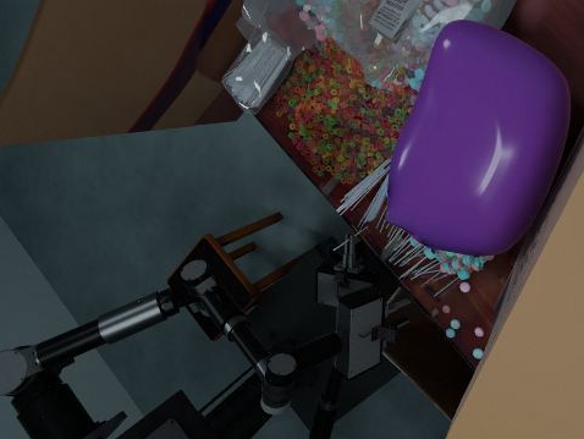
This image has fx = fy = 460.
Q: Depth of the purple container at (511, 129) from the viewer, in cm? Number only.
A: 59.0
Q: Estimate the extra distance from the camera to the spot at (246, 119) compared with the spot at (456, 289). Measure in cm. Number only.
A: 104.4
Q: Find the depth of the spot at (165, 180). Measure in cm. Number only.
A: 249.7
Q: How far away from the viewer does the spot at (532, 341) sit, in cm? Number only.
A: 49.1
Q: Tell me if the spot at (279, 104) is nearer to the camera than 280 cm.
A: yes
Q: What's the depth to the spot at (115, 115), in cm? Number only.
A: 116.0
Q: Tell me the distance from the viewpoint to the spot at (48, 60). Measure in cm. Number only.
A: 90.4
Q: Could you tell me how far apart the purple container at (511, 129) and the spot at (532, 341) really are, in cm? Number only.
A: 28.6
